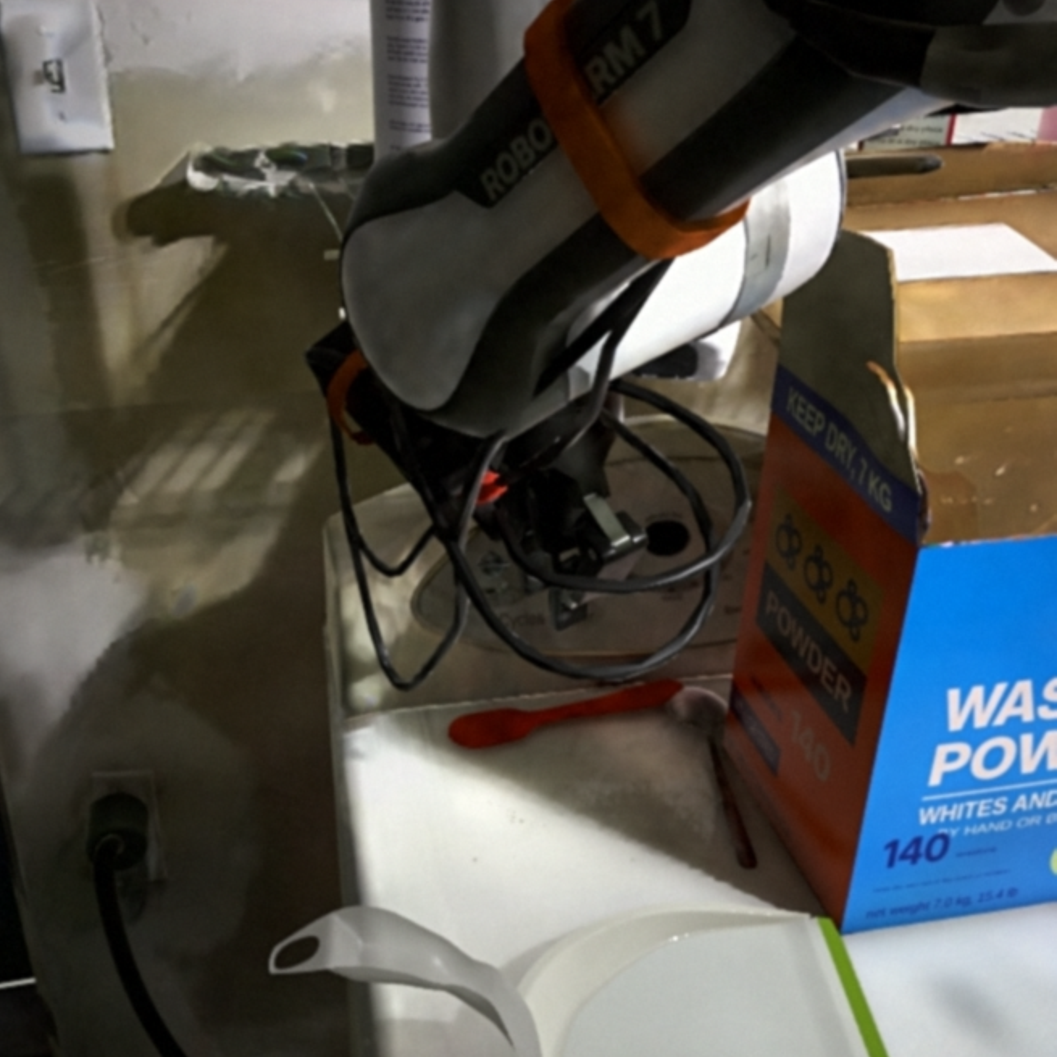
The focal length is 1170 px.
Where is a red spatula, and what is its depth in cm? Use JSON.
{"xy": [476, 730], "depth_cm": 77.5}
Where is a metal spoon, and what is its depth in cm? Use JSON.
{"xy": [706, 712], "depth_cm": 76.7}
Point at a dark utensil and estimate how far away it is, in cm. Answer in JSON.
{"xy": [873, 168], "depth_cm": 64.4}
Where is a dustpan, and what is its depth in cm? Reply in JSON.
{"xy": [725, 1035], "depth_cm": 56.9}
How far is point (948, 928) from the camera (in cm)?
62.7
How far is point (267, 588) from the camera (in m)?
1.140
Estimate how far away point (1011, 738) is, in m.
0.580
